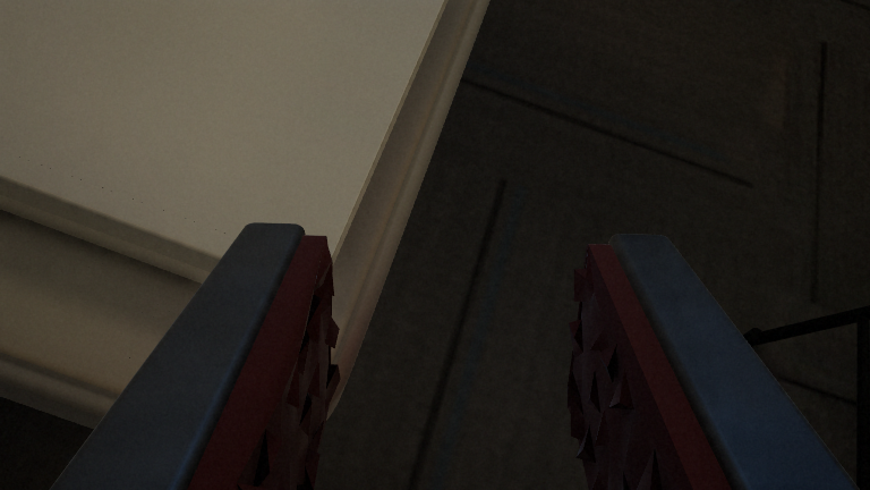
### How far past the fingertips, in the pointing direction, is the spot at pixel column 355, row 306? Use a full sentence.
In the pointing direction, the distance still to close between the jaws and the spot at pixel column 355, row 306 is 21.4 cm.

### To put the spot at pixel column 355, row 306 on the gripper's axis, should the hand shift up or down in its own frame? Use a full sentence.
To aim directly at the spot at pixel column 355, row 306, the end effector must shift, in its own frame, down.

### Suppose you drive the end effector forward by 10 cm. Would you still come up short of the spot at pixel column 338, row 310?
yes

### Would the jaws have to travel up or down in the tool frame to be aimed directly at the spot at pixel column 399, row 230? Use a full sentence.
To aim directly at the spot at pixel column 399, row 230, the end effector must shift, in its own frame, down.

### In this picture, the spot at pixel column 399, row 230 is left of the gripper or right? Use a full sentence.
Compared with the jaws, the spot at pixel column 399, row 230 is off to the left.

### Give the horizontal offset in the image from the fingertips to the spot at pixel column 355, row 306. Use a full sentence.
Seen from the wrist camera, the spot at pixel column 355, row 306 is offset from the fingertips by 3.7 cm left.

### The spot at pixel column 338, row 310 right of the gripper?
no

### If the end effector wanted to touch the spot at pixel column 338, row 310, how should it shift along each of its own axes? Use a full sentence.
The TCP reaches the spot at pixel column 338, row 310 after a tool-frame translation of 4.3 cm left, 10.7 cm down and 21.0 cm forward.

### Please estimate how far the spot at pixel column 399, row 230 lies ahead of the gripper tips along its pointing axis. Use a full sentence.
Measured along the approach axis, the fingertips are short of the spot at pixel column 399, row 230 by 25.0 cm.

